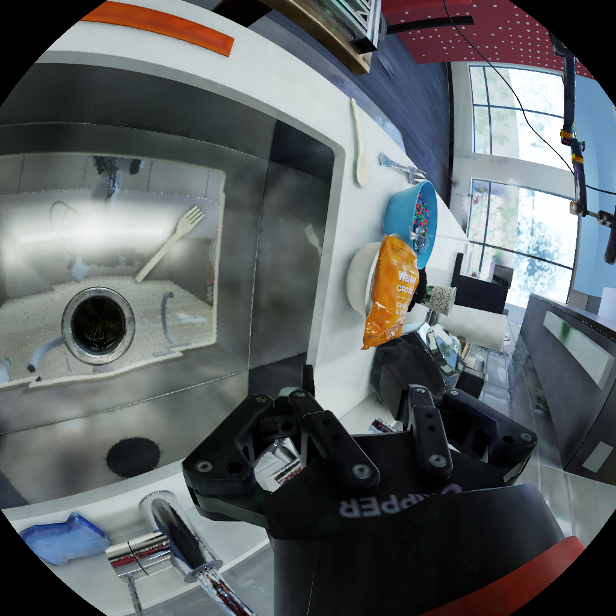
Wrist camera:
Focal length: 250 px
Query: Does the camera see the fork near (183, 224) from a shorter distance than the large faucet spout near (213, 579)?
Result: no
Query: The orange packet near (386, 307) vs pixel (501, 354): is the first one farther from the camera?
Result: no
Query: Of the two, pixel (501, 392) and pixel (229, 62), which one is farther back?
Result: Pixel (501, 392) is further away.
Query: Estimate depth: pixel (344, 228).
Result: It's about 35 cm away.
